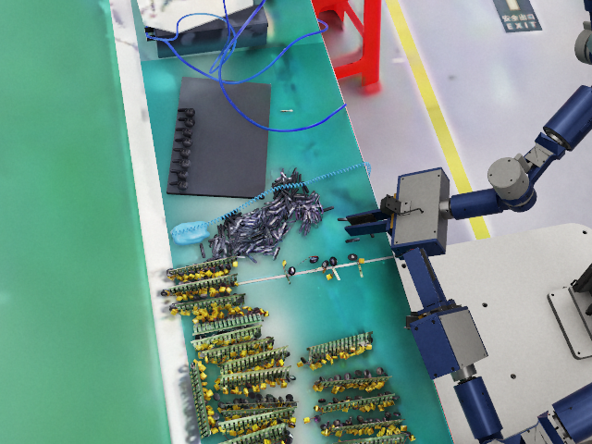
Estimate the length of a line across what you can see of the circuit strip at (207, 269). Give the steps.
Real span ~ 12.5 cm
Opposite edges: (167, 277), (237, 264)
Span in pixels = sqrt((237 - 167)**2 + (277 - 264)**2) = 71 px
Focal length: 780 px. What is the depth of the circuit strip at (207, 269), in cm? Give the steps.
Distance from the camera = focal length * real span / span in pixels = 780 * 12.5 / 71 = 137.3 cm
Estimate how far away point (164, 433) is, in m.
1.246
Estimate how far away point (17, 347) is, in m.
1.298
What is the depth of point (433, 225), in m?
1.302
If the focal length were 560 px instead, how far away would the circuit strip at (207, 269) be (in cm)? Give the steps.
Distance from the camera = focal length * real span / span in pixels = 560 * 12.5 / 71 = 98.6 cm
